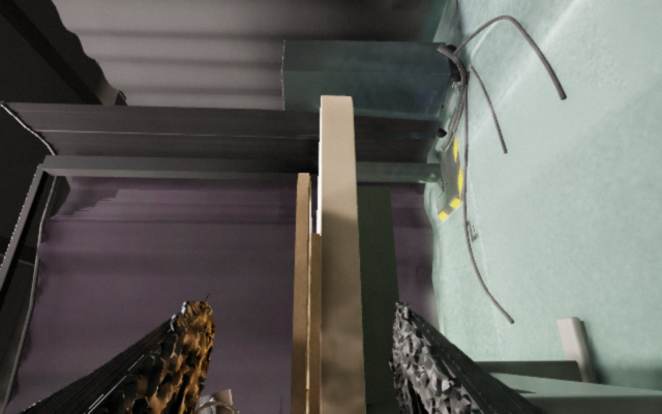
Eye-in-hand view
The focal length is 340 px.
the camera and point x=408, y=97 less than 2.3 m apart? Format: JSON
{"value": true}

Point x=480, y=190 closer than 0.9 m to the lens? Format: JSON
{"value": false}

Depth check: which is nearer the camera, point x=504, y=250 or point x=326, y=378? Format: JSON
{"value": "point x=326, y=378"}

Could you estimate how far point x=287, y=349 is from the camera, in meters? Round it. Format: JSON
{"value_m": 1.7}

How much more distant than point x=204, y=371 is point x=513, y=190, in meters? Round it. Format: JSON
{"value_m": 1.1}

